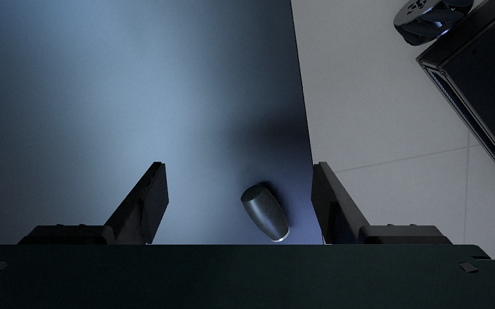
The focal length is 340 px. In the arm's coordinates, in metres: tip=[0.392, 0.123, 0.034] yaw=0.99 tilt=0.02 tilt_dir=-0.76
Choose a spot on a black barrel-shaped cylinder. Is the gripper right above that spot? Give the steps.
Black barrel-shaped cylinder: pixel (268, 215)
Spot straight below the gripper: (242, 130)
Offset right in the image ≈ 0.020 m
Offset up in the image ≈ -0.062 m
Image right, in the arm's axes = (cos(yaw), sin(yaw)) = (cos(0.99), sin(0.99)) = (0.549, 0.836)
Image up, in the arm's axes = (-sin(yaw), cos(yaw)) = (-0.836, 0.549)
Move = offset right × image right + offset up × image up = 0.020 × (0.549, 0.836) + (-0.062) × (-0.836, 0.549) = (0.063, -0.017) m
Goal = tip + move = (0.392, 0.123) + (0.063, -0.017) = (0.455, 0.106) m
Length of the move = √(0.063² + (-0.017)²) = 0.065 m
Lined up (within 0.02 m)? 0.065 ≥ 0.02, so no
